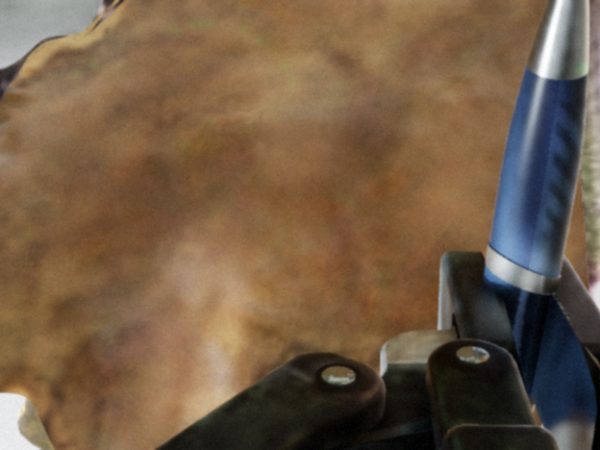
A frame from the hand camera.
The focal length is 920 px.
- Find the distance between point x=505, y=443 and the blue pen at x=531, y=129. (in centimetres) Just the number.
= 5.0
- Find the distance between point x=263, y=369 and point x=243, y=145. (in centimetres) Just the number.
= 5.0
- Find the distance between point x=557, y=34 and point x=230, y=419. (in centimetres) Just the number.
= 6.5
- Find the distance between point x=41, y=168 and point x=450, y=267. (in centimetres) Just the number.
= 7.7
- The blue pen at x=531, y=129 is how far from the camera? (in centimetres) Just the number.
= 12.8
